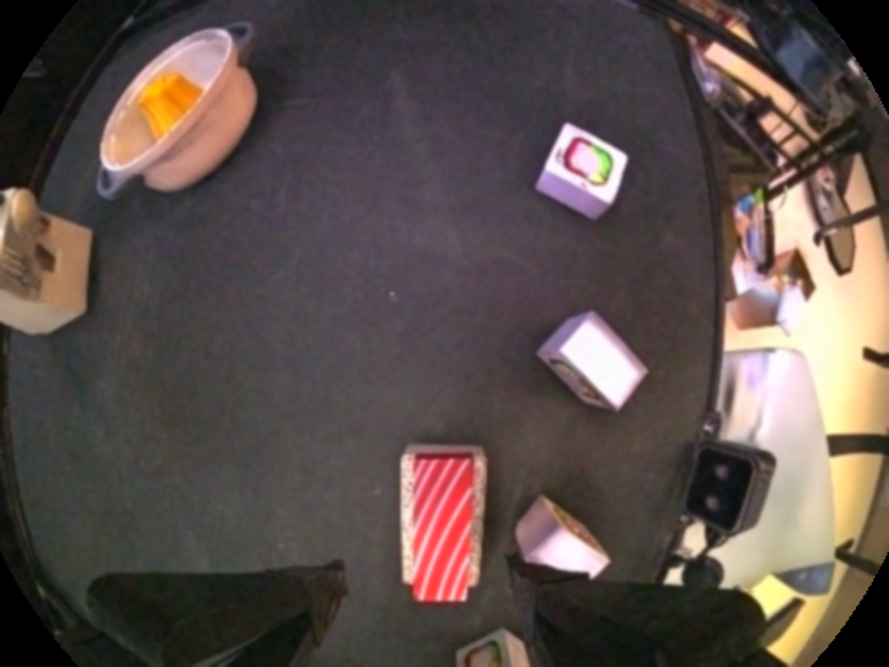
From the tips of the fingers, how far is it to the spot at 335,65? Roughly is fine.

29 centimeters from the fingertips.

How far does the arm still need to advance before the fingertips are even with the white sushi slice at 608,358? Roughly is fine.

3 centimeters more.

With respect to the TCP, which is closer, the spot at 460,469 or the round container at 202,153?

My pick is the spot at 460,469.

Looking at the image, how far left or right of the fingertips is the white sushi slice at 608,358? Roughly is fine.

Probably 7 centimeters right.

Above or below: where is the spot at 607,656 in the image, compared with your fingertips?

The spot at 607,656 appears below the fingertips in the image.

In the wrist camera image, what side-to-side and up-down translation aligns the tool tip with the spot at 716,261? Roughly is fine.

18 centimeters right and 13 centimeters up, then it's aligned.

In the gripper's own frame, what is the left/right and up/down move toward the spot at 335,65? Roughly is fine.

The alignment correction needed for the spot at 335,65 in the gripper's own frame is 7 centimeters left and 28 centimeters up.

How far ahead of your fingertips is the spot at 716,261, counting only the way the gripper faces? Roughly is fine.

About 6 centimeters, forward only.

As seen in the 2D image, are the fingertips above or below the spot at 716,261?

In the 2D image, the fingertips are below the spot at 716,261.

